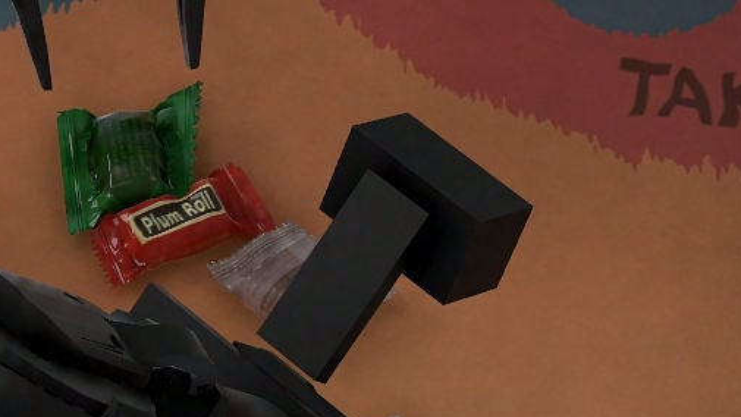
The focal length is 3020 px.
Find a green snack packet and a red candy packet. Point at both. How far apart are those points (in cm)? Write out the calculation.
Green snack packet: pixel (156, 157), depth ≈ 107.3 cm
Red candy packet: pixel (204, 207), depth ≈ 106.4 cm
Gap in the image plane ≈ 2.6 cm
Depth gap = 107.3 - 106.4 = 0.9 cm
Straight-line distance = √(gap in the image plane² + depth gap²) = √(2.6² + 0.9²) = 2.8 cm
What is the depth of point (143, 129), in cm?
107.9
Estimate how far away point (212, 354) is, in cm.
74.6
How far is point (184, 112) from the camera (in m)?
1.092
